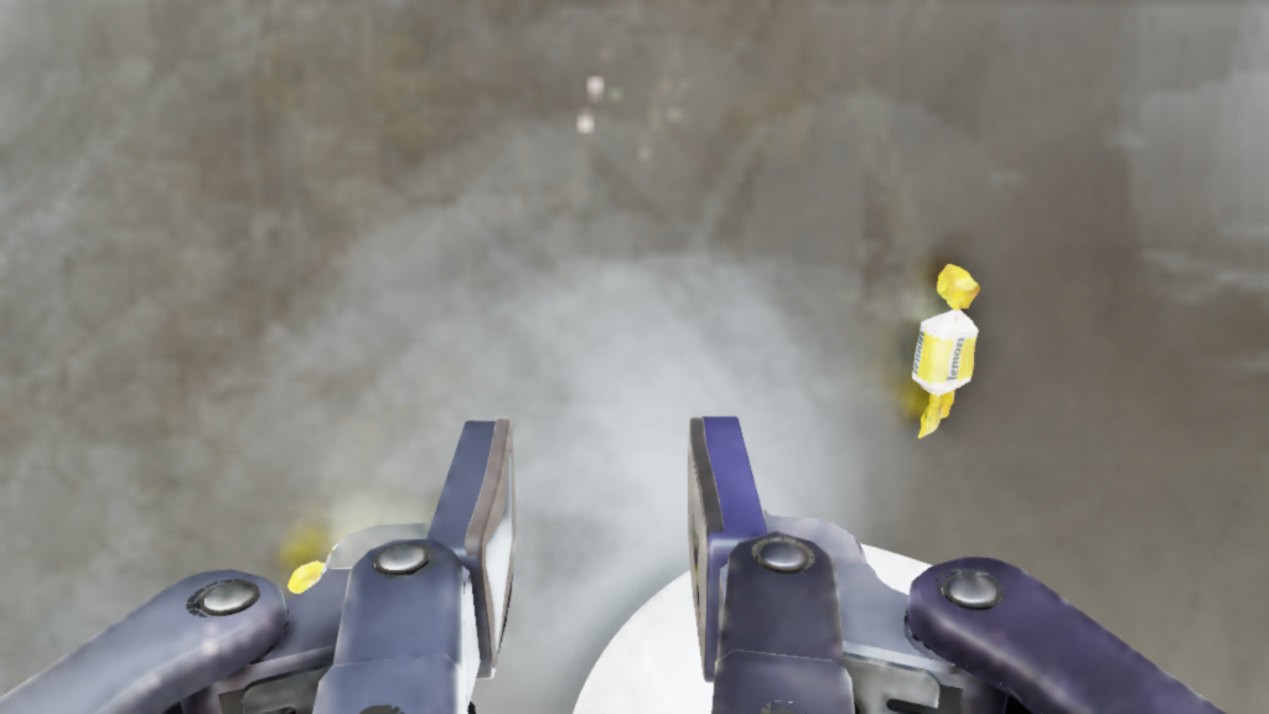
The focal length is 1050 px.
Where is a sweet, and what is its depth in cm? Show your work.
Location: (943, 342)
Endpoints: (934, 430), (956, 266)
Size in the image = √((956 - 934)² + (430 - 266)²) = 165 px
Physical size ≈ 5.0 cm
Distance = focal length · physical size / size in the image = 1050 · 5.0 / 165 = 31.8 cm
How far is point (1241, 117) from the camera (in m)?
0.331
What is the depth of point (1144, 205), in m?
0.328
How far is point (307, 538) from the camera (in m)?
0.253
